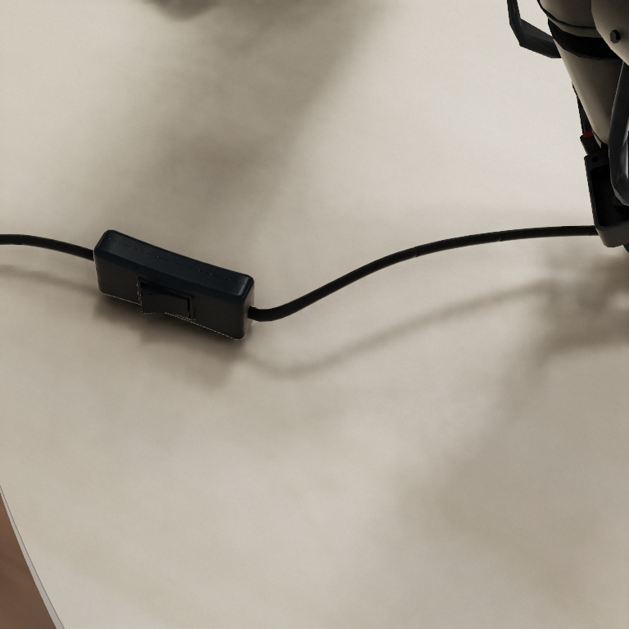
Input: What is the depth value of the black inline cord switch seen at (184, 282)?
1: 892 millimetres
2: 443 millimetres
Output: 2
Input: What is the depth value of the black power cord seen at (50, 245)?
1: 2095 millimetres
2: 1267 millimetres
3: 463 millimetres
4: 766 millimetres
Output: 3
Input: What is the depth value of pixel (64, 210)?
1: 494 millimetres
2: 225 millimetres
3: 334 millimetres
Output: 1
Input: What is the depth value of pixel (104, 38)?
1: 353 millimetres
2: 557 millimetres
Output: 2
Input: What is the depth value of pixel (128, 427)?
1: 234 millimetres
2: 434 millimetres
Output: 2
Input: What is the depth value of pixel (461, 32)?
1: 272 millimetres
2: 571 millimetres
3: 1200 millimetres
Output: 2
